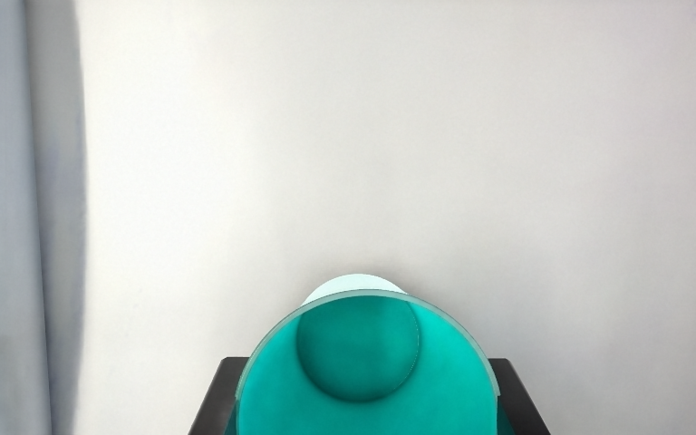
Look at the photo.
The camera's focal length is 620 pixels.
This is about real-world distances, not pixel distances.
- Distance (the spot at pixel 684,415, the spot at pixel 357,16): 16.1 cm.
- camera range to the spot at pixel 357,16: 19.2 cm.
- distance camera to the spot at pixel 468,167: 19.3 cm.
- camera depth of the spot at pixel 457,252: 19.4 cm.
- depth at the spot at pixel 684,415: 19.3 cm.
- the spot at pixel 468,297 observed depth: 19.4 cm.
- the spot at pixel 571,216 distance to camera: 19.2 cm.
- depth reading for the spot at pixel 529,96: 19.1 cm.
